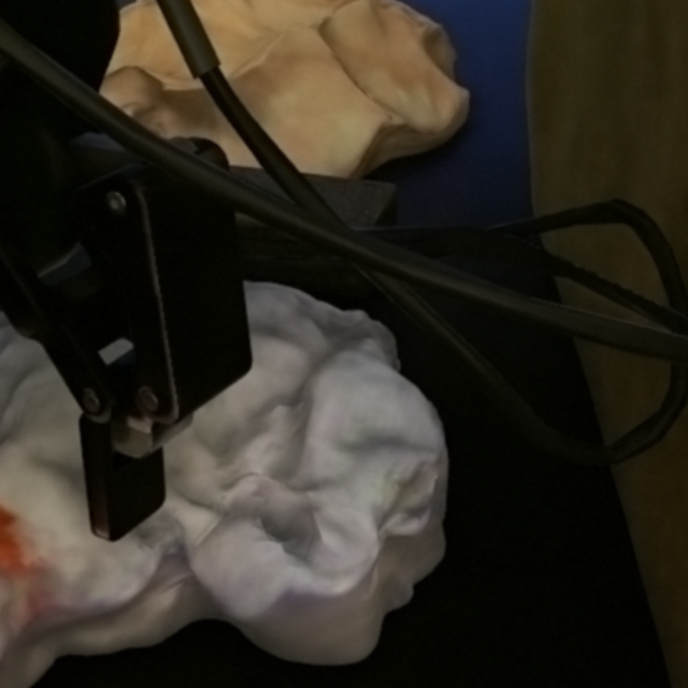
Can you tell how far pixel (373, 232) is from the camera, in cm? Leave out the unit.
38.6
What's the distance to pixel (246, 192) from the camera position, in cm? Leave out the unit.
20.4
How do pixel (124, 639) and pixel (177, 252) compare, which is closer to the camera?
pixel (177, 252)
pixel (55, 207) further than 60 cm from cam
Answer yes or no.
No.
